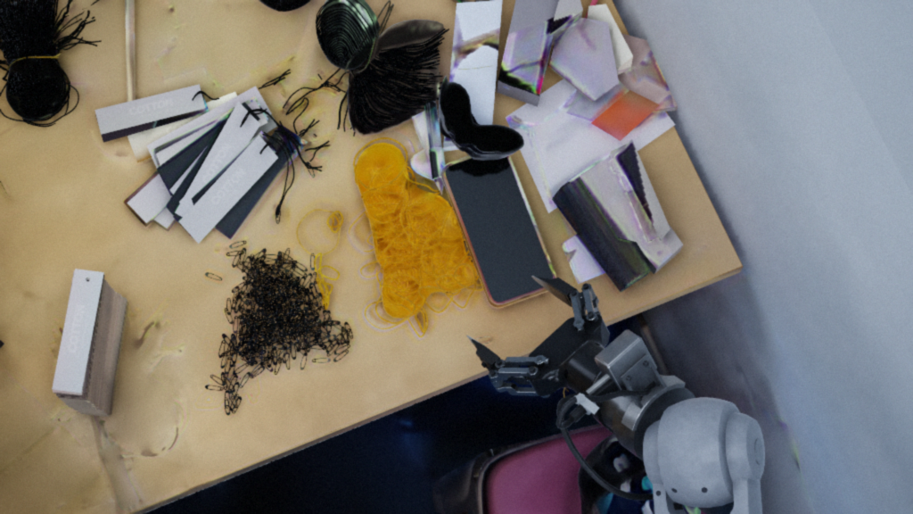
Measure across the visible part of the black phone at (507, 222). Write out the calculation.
Physical span: about 7.9 cm
Endpoints: (464, 239), (532, 214)
Span in pixels = sqrt((532 - 464)^2 + (239 - 214)^2) = 72 px
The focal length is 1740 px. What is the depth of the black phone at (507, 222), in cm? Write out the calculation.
Distance from the camera = focal length * physical span / span in pixels = 1740 * 7.9 / 72 = 190.9 cm
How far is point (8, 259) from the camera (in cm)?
189.1
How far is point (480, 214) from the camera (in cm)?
189.1
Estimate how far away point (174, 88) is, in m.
1.947
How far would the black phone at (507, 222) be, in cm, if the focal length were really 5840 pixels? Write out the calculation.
Distance from the camera = focal length * physical span / span in pixels = 5840 * 7.9 / 72 = 640.8 cm
